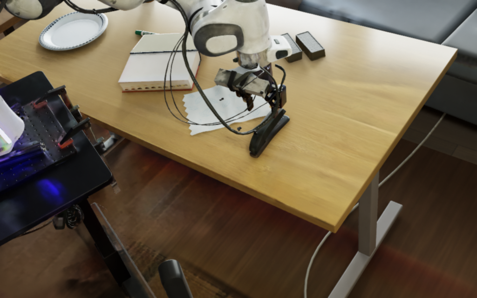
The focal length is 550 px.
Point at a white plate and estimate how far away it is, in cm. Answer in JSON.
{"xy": [55, 34], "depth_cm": 208.6}
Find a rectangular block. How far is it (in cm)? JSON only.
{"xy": [312, 52], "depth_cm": 171.4}
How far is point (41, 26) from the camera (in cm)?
214.8
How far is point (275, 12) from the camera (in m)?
1.97
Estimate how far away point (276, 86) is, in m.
1.30
